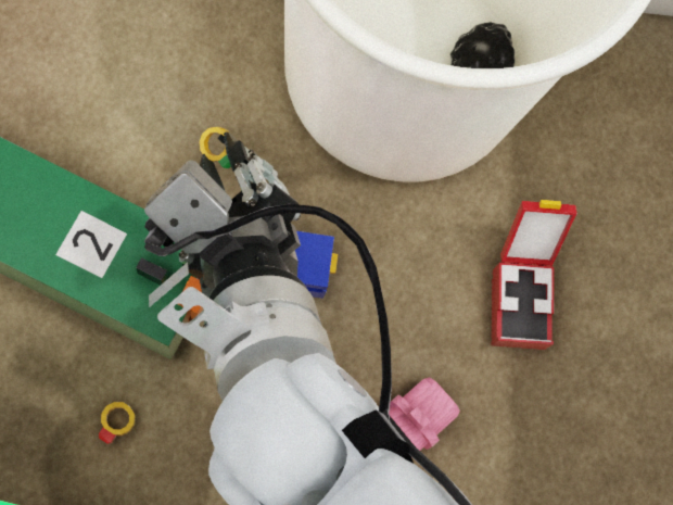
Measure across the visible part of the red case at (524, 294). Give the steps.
Actual span ~ 12.4 cm
Endpoints: (515, 347), (542, 200)
Span in pixels = sqrt((542 - 515)**2 + (347 - 200)**2) = 149 px
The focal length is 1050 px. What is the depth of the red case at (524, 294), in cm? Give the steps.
Depth = focal length * actual span / span in pixels = 1050 * 12.4 / 149 = 87.4 cm
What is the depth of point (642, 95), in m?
0.94
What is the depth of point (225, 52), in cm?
91.5
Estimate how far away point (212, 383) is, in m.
0.85
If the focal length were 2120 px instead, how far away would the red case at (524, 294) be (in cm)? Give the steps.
Depth = focal length * actual span / span in pixels = 2120 * 12.4 / 149 = 176.4 cm
